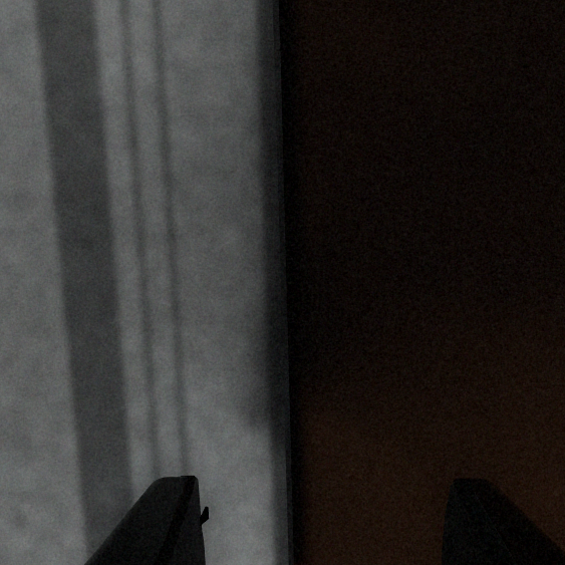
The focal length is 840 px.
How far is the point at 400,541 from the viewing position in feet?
0.427

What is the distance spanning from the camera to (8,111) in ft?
0.319

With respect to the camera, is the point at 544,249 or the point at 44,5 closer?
the point at 44,5

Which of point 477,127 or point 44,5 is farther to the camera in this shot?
point 477,127

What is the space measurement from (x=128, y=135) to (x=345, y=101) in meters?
0.029

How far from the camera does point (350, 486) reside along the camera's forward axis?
0.413 feet

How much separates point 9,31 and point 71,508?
0.199 feet

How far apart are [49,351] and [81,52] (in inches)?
1.45

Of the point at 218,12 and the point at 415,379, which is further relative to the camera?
the point at 415,379

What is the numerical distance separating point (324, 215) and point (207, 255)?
0.71 inches

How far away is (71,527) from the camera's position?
0.112 meters

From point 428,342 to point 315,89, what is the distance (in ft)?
0.131

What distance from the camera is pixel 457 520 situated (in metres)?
0.087

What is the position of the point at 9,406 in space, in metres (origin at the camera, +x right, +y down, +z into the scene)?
(-0.034, 0.016, 0.106)

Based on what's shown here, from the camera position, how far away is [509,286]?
0.123 meters

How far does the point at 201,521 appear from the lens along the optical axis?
9.6 centimetres

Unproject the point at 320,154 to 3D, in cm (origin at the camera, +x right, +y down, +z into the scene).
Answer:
(0.5, -1.7, 11.2)

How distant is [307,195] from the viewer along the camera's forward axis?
0.113 metres

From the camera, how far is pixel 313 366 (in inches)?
4.71

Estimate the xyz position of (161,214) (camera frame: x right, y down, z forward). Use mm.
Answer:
(-15, -8, 104)

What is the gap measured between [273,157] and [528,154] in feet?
0.125
